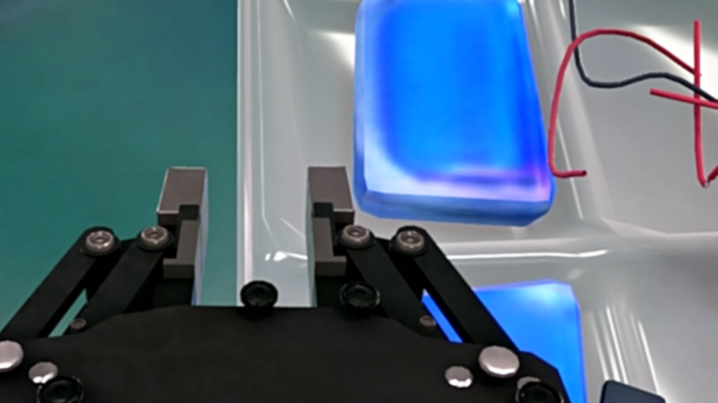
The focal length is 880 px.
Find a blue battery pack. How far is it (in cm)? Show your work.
Position in the image: (474, 77)
Opposite edges: (354, 105), (540, 107)
Size in pixels = √((540 - 354)² + (107 - 105)²) = 186 px
Actual size ≈ 5.3 cm
Distance = focal length × actual size / size in pixels = 880 × 5.3 / 186 = 25.1 cm
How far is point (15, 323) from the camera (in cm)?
14.2
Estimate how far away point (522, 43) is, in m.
0.263
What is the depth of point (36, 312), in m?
0.145
